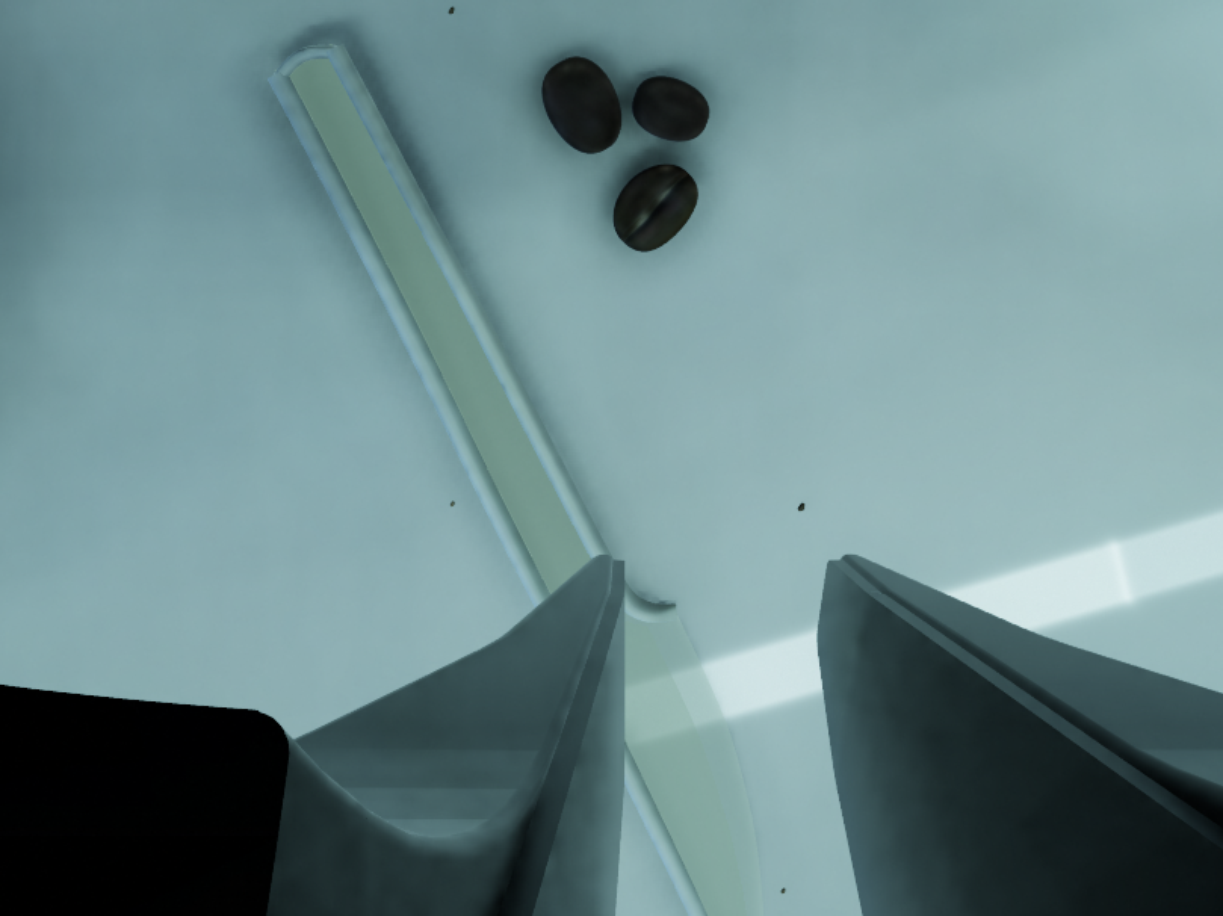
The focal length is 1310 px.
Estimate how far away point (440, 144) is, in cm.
16.6
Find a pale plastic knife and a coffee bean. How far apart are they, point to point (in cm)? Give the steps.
Pale plastic knife: at (398, 219), depth ≈ 16.5 cm
Coffee bean: at (650, 219), depth ≈ 16.3 cm
Offset across the image ≈ 3.2 cm
Depth offset = 16.5 − 16.3 = 0.2 cm
Total distance = √(offset across the image² + depth offset²) = √(3.2² + 0.2²) = 3.2 cm
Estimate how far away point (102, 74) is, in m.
0.163
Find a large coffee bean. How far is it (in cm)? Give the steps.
Location: (585, 127)
Opposite edges: (561, 61), (604, 149)
Apparent size = √((604 − 561)² + (149 − 61)²) = 98 px
Actual size ≈ 1.2 cm
Distance from the camera = focal length × actual size / apparent size = 1310 × 1.2 / 98 = 16.0 cm
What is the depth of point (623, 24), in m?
0.162
